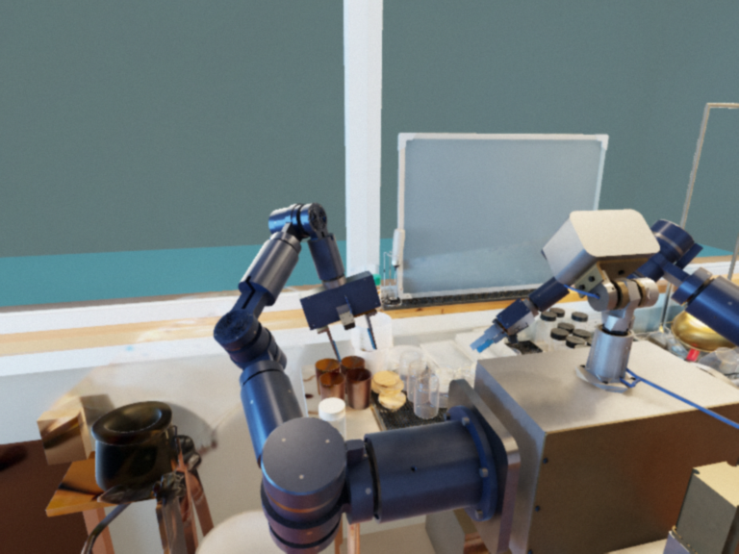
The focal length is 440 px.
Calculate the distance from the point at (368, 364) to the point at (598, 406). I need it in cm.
approximately 77.8cm

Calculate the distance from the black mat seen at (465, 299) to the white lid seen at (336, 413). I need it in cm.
approximately 65.9cm

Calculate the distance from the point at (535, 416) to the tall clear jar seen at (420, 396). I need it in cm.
approximately 59.9cm

